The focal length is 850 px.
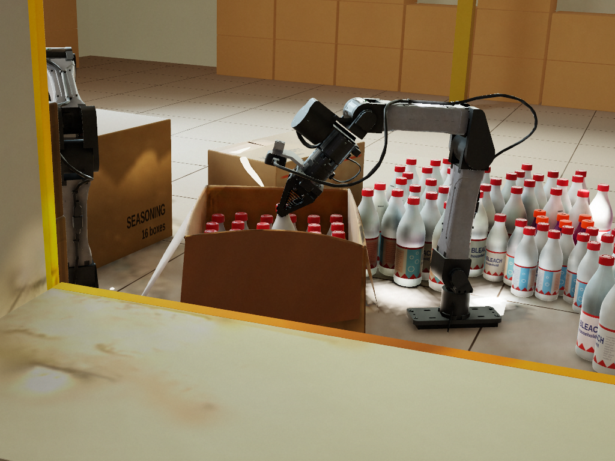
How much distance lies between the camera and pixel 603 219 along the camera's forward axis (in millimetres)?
2203

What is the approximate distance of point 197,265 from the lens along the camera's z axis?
1.563 meters

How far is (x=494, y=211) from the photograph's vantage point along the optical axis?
2160mm

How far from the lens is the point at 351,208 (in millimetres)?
1879

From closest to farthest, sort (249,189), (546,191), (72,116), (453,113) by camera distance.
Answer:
(72,116)
(453,113)
(249,189)
(546,191)

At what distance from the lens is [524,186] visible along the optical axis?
90.56 inches

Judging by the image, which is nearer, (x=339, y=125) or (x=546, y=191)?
(x=339, y=125)

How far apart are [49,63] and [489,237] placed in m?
1.101

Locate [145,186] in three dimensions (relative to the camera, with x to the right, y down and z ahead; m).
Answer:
(-0.423, -0.113, 2.208)

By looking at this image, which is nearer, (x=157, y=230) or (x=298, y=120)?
(x=298, y=120)

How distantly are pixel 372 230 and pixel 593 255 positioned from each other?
51.4 centimetres

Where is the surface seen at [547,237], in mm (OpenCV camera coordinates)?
(572, 16, 2021)

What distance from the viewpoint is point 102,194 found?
81.13 inches

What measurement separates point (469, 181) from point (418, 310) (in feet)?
1.046

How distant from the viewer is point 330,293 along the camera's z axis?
156.6cm

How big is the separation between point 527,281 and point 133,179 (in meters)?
1.006

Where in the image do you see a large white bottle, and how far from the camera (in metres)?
[406,256], 2.027 metres

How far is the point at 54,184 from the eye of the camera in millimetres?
1277
